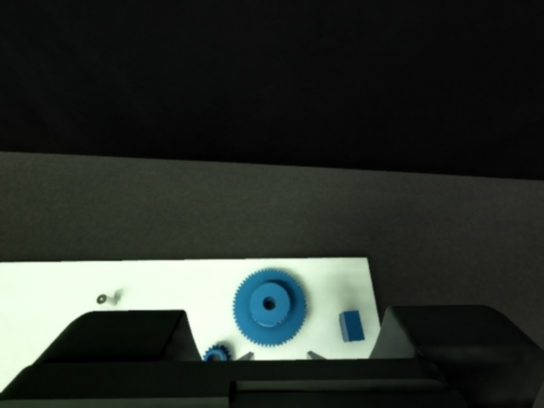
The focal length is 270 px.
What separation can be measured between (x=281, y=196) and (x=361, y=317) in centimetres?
14.0

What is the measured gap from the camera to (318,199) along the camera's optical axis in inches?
11.74

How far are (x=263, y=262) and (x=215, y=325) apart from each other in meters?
0.068

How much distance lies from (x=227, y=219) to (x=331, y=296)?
0.417 ft

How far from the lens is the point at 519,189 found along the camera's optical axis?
305 mm

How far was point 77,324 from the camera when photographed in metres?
0.046

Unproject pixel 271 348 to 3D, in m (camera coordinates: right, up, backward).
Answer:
(0.000, -0.117, -0.222)

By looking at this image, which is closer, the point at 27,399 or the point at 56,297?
the point at 27,399

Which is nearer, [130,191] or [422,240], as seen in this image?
[422,240]

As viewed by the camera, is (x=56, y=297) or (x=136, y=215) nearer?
(x=56, y=297)

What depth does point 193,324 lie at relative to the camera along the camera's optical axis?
9.09 inches

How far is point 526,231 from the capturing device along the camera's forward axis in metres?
0.281

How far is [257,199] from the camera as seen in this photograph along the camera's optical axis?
0.298 metres

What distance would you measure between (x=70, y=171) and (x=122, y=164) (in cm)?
5.9

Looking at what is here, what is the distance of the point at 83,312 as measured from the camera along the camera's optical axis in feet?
0.771

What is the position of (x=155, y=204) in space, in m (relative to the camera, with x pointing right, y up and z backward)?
(-0.126, 0.000, -0.294)

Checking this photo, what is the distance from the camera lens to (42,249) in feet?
0.882
